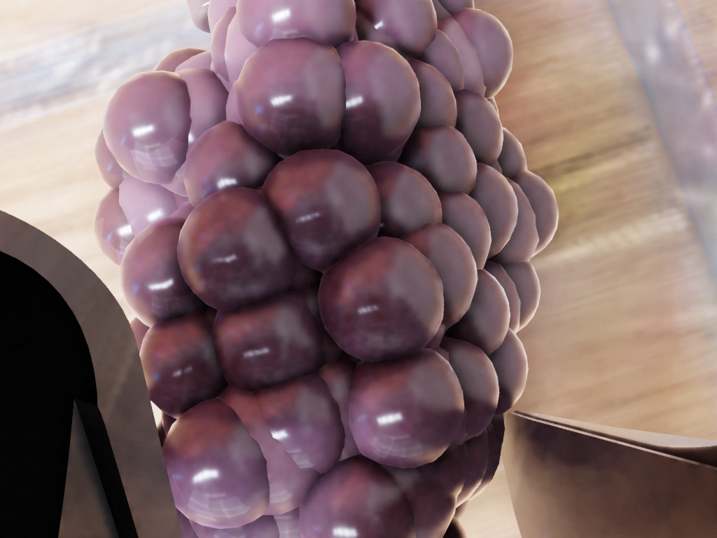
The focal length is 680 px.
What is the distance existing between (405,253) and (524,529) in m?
0.056

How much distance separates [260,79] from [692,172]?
0.138m

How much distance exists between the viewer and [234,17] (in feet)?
0.373

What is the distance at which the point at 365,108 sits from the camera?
0.347 ft

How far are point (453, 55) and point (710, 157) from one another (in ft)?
0.335

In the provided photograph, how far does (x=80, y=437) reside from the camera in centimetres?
1.7

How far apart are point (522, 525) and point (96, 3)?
0.586 ft

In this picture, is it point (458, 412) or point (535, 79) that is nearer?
point (458, 412)

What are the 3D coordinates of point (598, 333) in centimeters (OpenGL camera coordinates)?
(6.4, -1.7, -18.3)

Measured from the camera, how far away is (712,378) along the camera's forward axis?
0.181 meters

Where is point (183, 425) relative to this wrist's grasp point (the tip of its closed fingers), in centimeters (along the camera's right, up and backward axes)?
(-1.9, 0.9, 3.5)

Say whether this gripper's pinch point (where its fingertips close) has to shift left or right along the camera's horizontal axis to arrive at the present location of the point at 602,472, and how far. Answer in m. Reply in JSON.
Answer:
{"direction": "right", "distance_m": 0.038}

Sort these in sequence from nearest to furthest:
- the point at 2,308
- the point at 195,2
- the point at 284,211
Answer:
the point at 2,308
the point at 284,211
the point at 195,2

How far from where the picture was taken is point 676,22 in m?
0.196

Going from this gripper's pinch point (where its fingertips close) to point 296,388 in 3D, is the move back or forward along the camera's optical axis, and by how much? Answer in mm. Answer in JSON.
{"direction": "back", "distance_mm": 34}

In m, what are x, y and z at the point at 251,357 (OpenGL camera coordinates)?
(-0.016, -0.013, -0.100)

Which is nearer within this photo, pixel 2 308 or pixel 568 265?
pixel 2 308

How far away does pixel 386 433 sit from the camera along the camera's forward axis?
0.100 meters

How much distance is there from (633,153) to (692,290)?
41 mm

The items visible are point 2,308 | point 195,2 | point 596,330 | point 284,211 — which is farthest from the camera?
point 596,330

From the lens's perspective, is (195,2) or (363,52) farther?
(195,2)

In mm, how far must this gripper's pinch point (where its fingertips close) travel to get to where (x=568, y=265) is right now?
88

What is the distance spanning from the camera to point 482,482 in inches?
4.77

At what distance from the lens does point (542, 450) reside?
10.9cm

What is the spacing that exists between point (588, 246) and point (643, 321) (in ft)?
0.081

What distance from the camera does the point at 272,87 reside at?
0.334ft

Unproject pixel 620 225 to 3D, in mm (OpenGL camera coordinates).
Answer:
(72, 12, -188)
